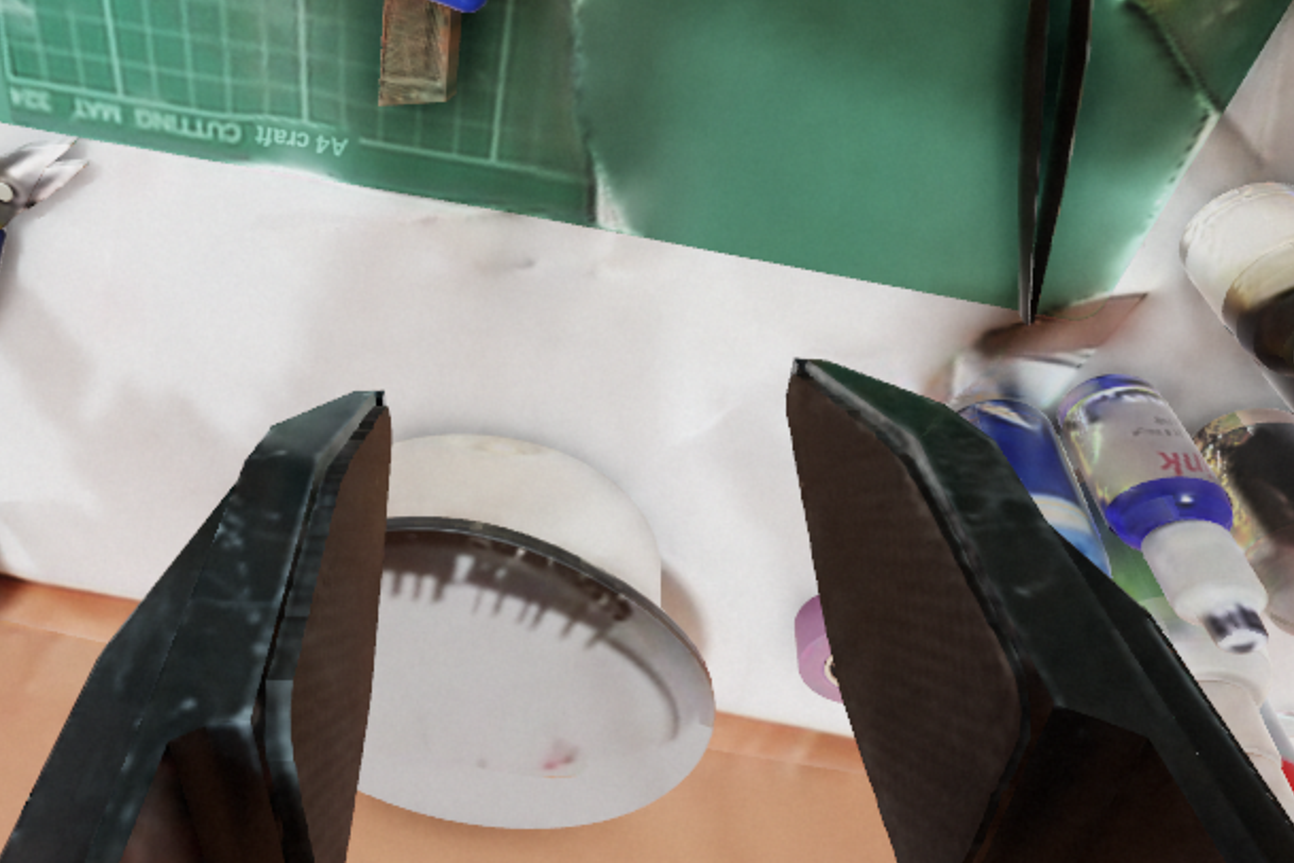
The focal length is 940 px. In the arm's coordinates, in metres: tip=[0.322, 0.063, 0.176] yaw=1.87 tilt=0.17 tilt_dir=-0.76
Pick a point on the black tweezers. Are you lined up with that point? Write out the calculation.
Black tweezers: at (1029, 128)
Spot straight below the gripper: (641, 15)
Offset right in the picture ≈ 0.088 m
Offset up in the picture ≈ -0.017 m
Picture right, in the arm's axes = (cos(yaw), sin(yaw)) = (cos(1.87), sin(1.87)) = (-0.295, 0.956)
Picture up, in the arm's axes = (-sin(yaw), cos(yaw)) = (-0.956, -0.295)
Move = offset right × picture right + offset up × picture up = 0.088 × (-0.295, 0.956) + (-0.017) × (-0.956, -0.295) = (-0.010, 0.089) m
Goal = tip + move = (0.322, 0.063) + (-0.010, 0.089) = (0.312, 0.152) m
Length of the move = √((-0.010)² + 0.089²) = 0.090 m
Lined up (within 0.02 m)? 0.090 ≥ 0.02, so no
